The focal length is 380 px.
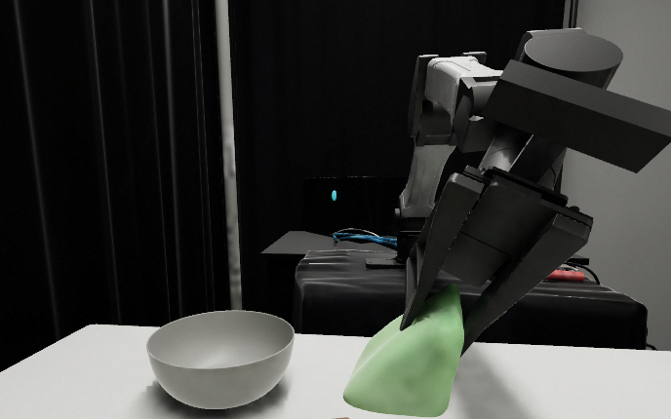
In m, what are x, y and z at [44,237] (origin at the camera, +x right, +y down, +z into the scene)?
(-0.631, 0.062, 0.751)

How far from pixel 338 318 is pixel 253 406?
279 millimetres

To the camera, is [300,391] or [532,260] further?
[300,391]

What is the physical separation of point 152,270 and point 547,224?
48.46 inches

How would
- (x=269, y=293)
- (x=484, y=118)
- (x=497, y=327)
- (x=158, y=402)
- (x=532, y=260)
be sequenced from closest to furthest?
(x=532, y=260) → (x=484, y=118) → (x=158, y=402) → (x=497, y=327) → (x=269, y=293)

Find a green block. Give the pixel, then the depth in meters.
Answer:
(416, 370), 0.242 meters

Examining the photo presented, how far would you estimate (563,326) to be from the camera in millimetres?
657

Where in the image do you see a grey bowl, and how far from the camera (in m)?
[249,365], 0.358 m

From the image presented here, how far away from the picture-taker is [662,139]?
0.22 meters

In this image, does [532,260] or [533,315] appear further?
[533,315]

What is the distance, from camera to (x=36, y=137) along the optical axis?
0.77 m

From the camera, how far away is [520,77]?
0.24 m

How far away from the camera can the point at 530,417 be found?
40.5cm

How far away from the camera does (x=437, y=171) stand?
2.326ft

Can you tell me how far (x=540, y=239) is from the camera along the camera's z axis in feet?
0.80

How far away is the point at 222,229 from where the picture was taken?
6.168 ft

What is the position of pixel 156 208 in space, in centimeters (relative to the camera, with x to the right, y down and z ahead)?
(-60.9, 0.0, 122.5)

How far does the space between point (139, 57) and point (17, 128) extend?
1.874ft

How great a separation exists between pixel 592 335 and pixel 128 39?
1.36 metres
